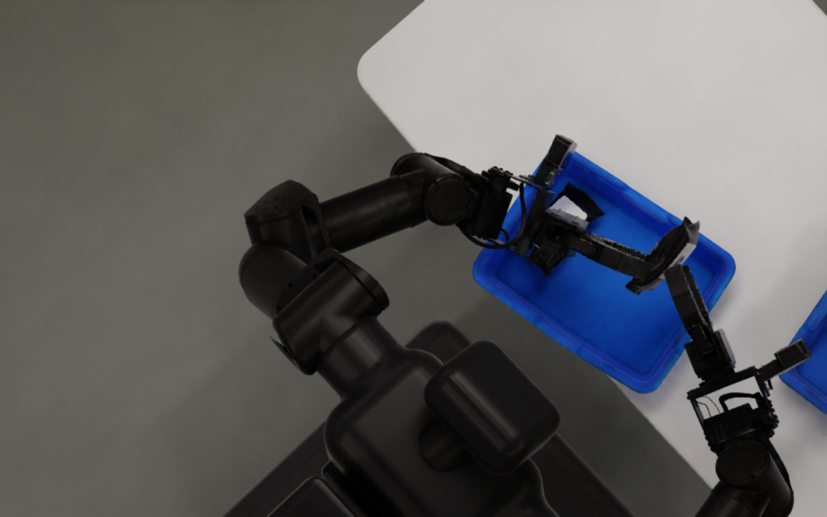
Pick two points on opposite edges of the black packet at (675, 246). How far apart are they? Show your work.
Physical size ≈ 13.6 cm
Opposite edges: (633, 293), (699, 220)
Size in pixels = √((699 - 633)² + (293 - 220)²) = 98 px
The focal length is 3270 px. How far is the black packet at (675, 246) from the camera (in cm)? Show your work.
Distance from the camera = focal length × physical size / size in pixels = 3270 × 13.6 / 98 = 453.8 cm
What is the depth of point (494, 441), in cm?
390.4
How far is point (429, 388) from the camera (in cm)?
393.9
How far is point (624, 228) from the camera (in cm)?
476.0
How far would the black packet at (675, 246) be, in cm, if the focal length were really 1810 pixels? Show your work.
Distance from the camera = focal length × physical size / size in pixels = 1810 × 13.6 / 98 = 251.2 cm
